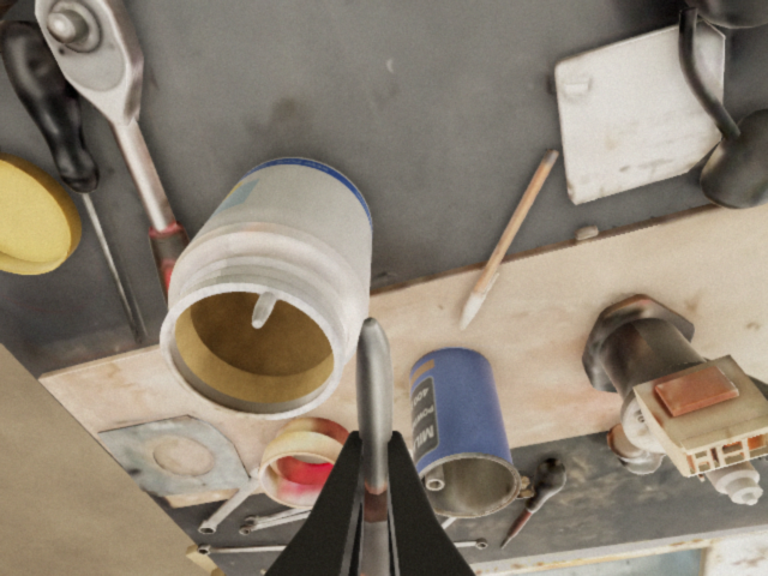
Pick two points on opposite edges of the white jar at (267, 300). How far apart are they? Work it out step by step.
True size ≈ 16.1 cm
Endpoints: (227, 413), (317, 160)
Size in pixels = sqrt((317 - 227)^2 + (413 - 160)^2) = 269 px
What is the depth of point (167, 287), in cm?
32.9
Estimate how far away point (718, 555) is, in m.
0.60
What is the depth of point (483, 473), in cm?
35.2
